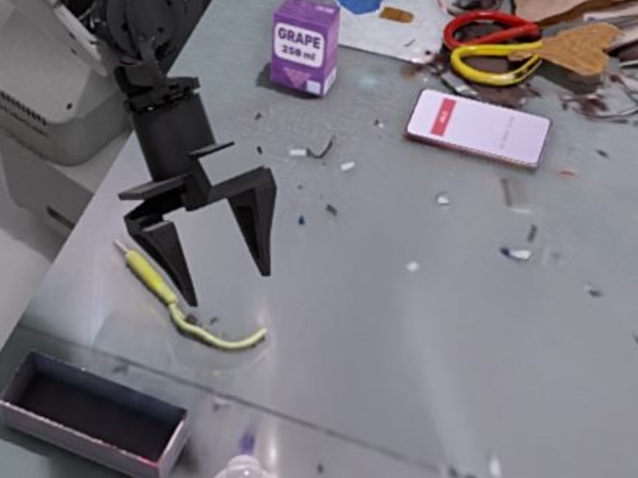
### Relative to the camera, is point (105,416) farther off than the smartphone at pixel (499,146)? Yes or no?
No.

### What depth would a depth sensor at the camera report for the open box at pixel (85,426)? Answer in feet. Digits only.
3.7

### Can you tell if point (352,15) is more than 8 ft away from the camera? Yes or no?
No.

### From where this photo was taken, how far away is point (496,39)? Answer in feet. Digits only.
4.8

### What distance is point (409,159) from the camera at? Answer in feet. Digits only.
4.5

